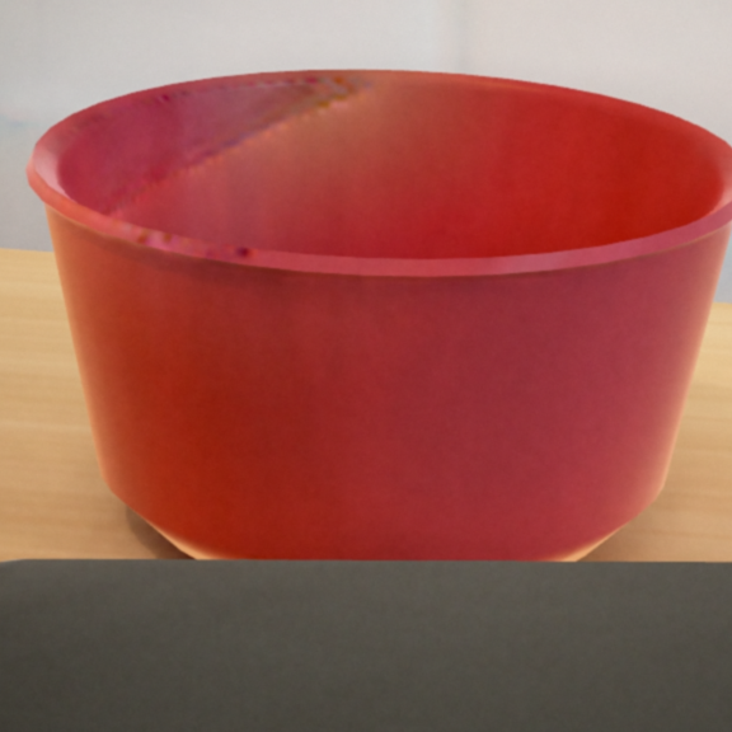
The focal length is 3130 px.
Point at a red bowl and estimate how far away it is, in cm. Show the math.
Location: (397, 296)
Edge pixels: (67, 313), (709, 316)
Apparent size = √((709 − 67)² + (316 − 313)²) = 642 px
Real size ≈ 8.8 cm
Depth = focal length × real size ÷ apparent size = 3130 × 8.8 ÷ 642 = 42.9 cm
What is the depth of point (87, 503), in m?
0.465
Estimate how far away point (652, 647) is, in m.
0.358
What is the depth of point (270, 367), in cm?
41.1
